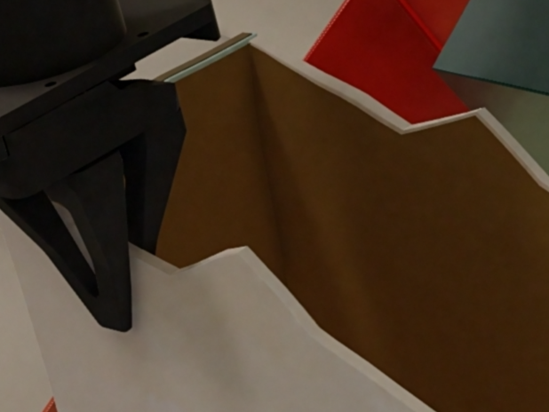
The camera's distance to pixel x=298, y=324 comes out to 70.8 cm.
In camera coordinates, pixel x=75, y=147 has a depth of 71.6 cm.
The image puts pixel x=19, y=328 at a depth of 108.1 cm.
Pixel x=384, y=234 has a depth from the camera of 84.0 cm.
